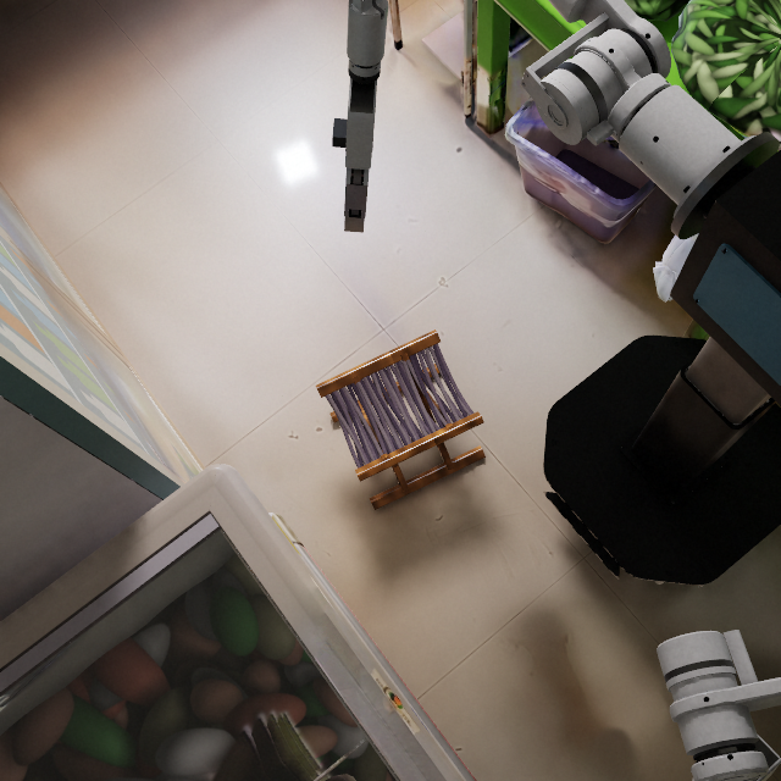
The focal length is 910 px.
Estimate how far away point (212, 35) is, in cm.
286.1
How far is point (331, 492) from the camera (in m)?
2.358
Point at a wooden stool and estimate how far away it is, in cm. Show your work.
Position in the image: (375, 406)
Edges: (347, 446), (459, 393)
Span in pixels = √((459 - 347)² + (446 - 393)²) = 124 px
True span ≈ 29.2 cm
Distance = focal length · true span / span in pixels = 910 · 29.2 / 124 = 214.3 cm
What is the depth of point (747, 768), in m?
0.795
